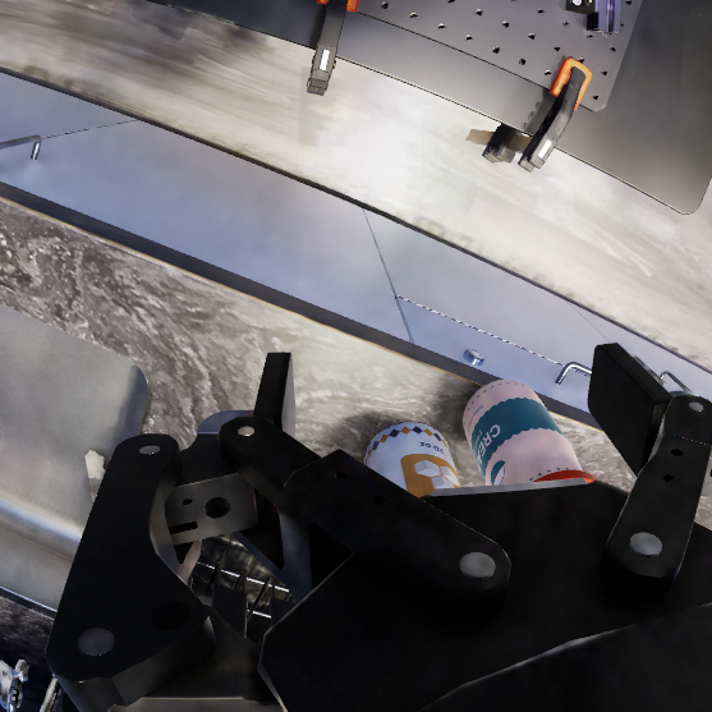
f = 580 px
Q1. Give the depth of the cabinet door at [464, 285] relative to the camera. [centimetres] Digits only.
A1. 87.3

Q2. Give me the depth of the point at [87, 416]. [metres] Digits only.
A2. 0.631

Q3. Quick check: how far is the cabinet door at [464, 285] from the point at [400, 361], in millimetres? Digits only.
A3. 449

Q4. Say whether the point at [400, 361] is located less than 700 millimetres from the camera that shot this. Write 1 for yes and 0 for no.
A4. 1

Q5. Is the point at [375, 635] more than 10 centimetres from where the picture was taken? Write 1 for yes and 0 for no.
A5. 0

